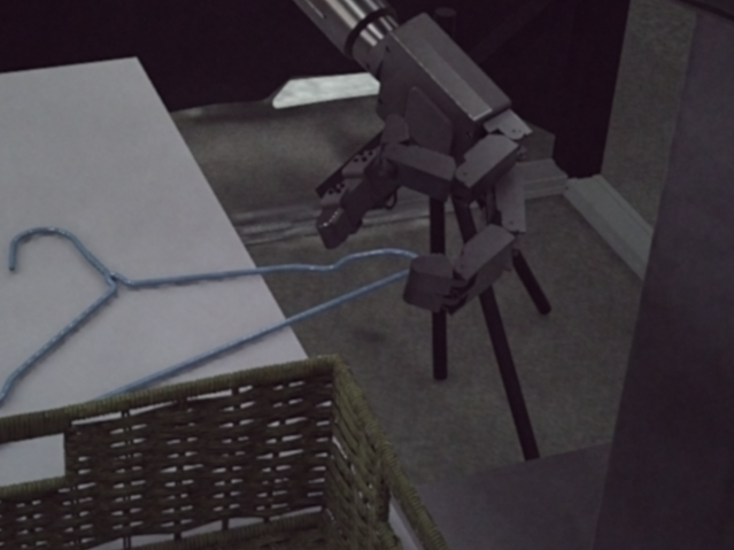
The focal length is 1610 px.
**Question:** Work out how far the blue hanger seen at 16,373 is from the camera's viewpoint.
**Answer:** Around 102.8 cm.

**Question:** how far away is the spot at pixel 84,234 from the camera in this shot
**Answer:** I'd say 118.1 cm.

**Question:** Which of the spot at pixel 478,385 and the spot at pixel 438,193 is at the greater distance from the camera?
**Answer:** The more distant is the spot at pixel 478,385.

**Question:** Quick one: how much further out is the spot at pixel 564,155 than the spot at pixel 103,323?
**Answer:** Roughly 142.1 cm.

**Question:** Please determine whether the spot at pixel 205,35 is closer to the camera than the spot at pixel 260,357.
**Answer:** no

